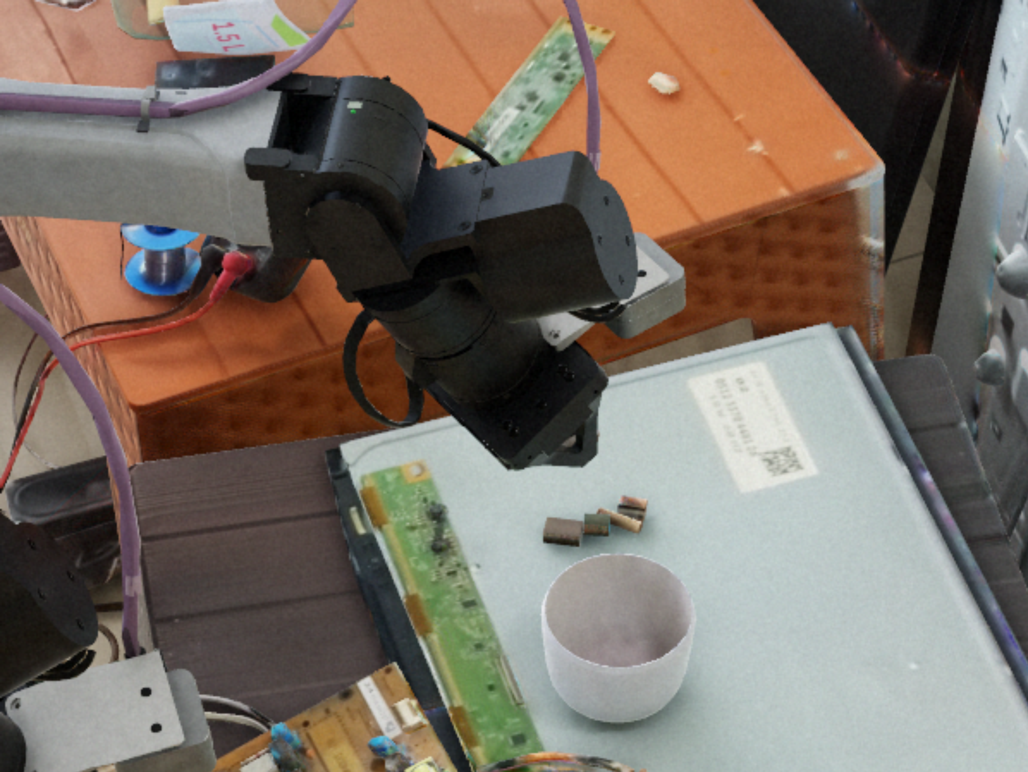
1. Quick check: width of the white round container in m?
0.08
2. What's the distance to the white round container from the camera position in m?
1.91
